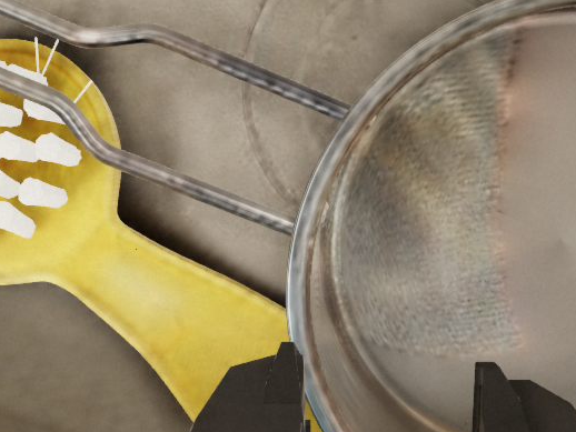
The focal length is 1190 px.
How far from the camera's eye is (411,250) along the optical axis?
0.215 metres

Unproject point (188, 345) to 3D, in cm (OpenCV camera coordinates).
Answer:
(-1.8, 2.4, 21.8)

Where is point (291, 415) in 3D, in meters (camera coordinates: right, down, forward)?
(0.001, 0.024, 0.142)

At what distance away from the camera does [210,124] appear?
0.211m

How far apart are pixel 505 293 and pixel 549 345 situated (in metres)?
0.013

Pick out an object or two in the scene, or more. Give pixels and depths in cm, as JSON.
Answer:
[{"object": "silver metal pan", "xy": [544, 133], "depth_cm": 20.8}]

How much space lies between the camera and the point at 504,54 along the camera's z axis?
204mm

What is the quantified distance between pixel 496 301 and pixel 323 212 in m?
0.043

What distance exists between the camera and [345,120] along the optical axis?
0.588ft

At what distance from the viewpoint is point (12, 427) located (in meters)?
0.217

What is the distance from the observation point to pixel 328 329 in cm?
20.9

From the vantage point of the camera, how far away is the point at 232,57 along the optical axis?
0.586 ft

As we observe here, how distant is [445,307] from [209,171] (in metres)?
0.050

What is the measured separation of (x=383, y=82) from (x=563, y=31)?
0.143 ft

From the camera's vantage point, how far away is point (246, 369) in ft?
0.503
